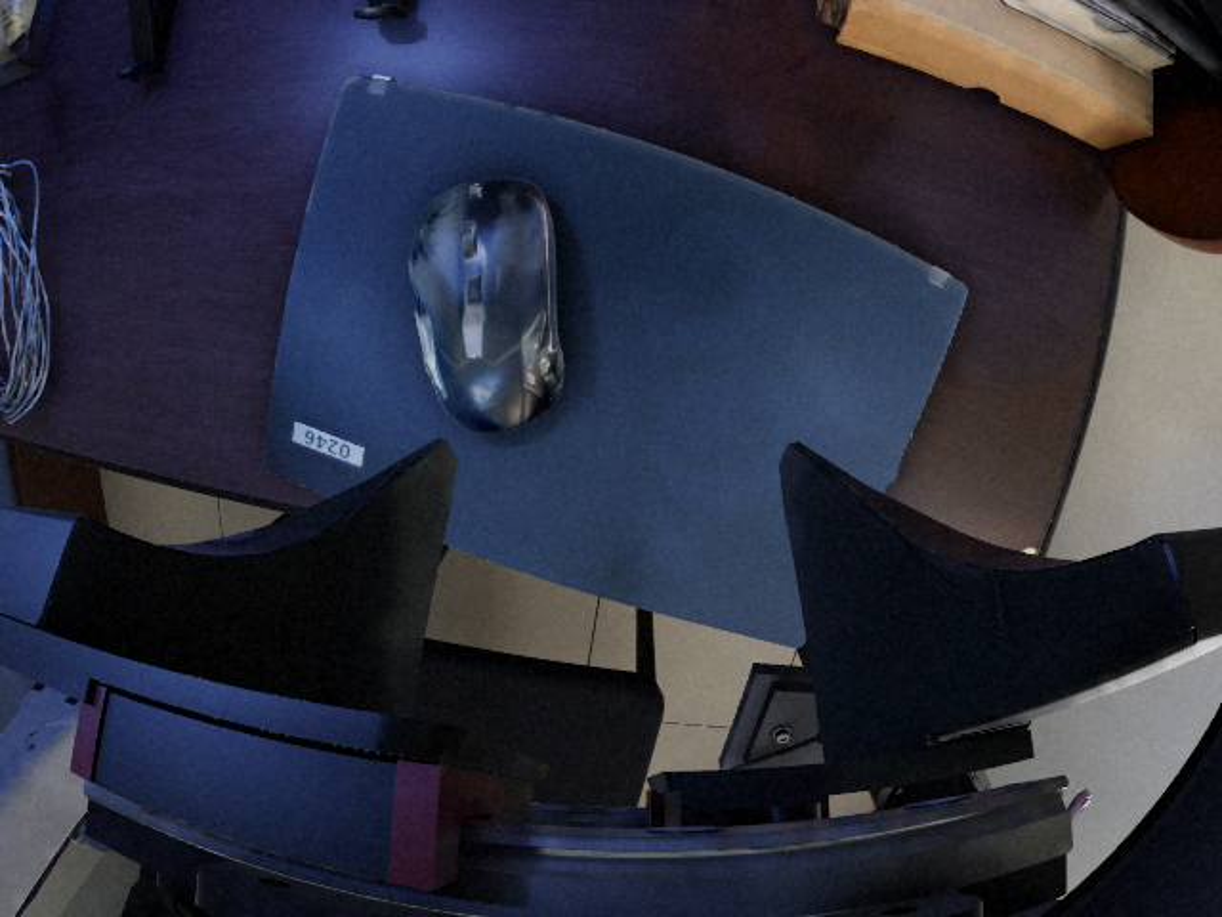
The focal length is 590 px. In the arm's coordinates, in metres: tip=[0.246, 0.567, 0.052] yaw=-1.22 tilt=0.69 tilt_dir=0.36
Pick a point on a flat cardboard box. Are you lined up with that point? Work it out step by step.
Flat cardboard box: at (990, 42)
Where the gripper would land if it went straight down: (623, 354)
Offset right in the picture ≈ 0.179 m
Offset up in the picture ≈ 0.174 m
Picture right, in the arm's axes = (cos(yaw), sin(yaw)) = (cos(-1.22), sin(-1.22)) = (0.344, -0.939)
Picture up, in the arm's axes = (-sin(yaw), cos(yaw)) = (0.939, 0.344)
Move = offset right × picture right + offset up × picture up = 0.179 × (0.344, -0.939) + 0.174 × (0.939, 0.344) = (0.225, -0.108) m
Target = tip + move = (0.246, 0.567) + (0.225, -0.108) = (0.471, 0.459) m
Distance to move = √(0.225² + (-0.108)²) = 0.250 m
Lined up (within 0.02 m)? 0.250 ≥ 0.02, so no
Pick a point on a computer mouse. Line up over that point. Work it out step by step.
Computer mouse: at (506, 358)
Where the gripper would land if it went straight down: (623, 354)
Offset right in the picture ≈ -0.050 m
Offset up in the picture ≈ 0.003 m
Picture right, in the arm's axes = (cos(yaw), sin(yaw)) = (cos(-1.22), sin(-1.22)) = (0.344, -0.939)
Picture up, in the arm's axes = (-sin(yaw), cos(yaw)) = (0.939, 0.344)
Move = offset right × picture right + offset up × picture up = -0.050 × (0.344, -0.939) + 0.003 × (0.939, 0.344) = (-0.014, 0.048) m
Target = tip + move = (0.246, 0.567) + (-0.014, 0.048) = (0.232, 0.615) m
Distance to move = √((-0.014)² + 0.048²) = 0.050 m
Lined up to begin with (within 0.02 m)? 0.050 ≥ 0.02, so no
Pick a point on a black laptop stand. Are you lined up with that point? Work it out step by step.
Black laptop stand: at (147, 48)
Where the gripper would land if it went straight down: (623, 354)
Offset right in the picture ≈ -0.305 m
Offset up in the picture ≈ 0.216 m
Picture right, in the arm's axes = (cos(yaw), sin(yaw)) = (cos(-1.22), sin(-1.22)) = (0.344, -0.939)
Picture up, in the arm's axes = (-sin(yaw), cos(yaw)) = (0.939, 0.344)
Move = offset right × picture right + offset up × picture up = -0.305 × (0.344, -0.939) + 0.216 × (0.939, 0.344) = (0.098, 0.361) m
Target = tip + move = (0.246, 0.567) + (0.098, 0.361) = (0.344, 0.928) m
Distance to move = √(0.098² + 0.361²) = 0.374 m
Lined up (within 0.02 m)? 0.374 ≥ 0.02, so no
